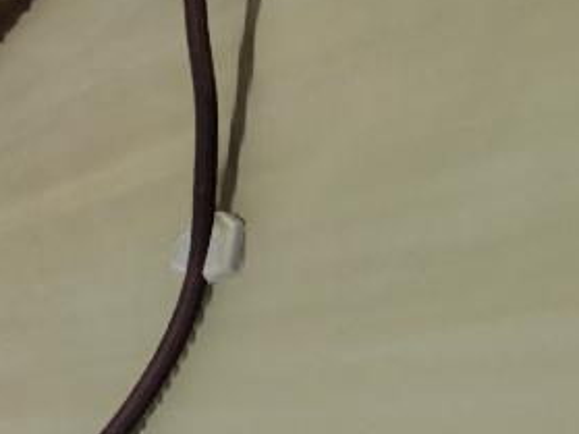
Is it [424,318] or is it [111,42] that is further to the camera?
[111,42]

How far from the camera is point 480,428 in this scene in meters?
0.112

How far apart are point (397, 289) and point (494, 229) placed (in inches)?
0.56

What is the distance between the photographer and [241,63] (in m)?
0.173

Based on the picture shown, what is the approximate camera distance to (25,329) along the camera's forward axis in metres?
0.195

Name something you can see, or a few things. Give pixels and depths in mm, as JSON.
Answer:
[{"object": "dark brown cable", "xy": [169, 349], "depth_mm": 154}, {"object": "small white scrap", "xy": [223, 262], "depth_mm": 152}]

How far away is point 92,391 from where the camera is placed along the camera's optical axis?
0.560 feet

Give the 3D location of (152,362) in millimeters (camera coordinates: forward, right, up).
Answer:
(155, -19, -21)

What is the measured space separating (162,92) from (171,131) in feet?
0.034

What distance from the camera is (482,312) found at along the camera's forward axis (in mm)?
118

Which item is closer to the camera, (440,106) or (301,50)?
(440,106)

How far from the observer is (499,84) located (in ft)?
0.423

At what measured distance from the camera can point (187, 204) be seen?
0.170 metres

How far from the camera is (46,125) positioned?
0.722 feet

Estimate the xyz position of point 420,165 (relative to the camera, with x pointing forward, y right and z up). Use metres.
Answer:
(0.134, 0.016, 0.006)

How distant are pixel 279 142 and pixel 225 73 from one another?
0.023 metres
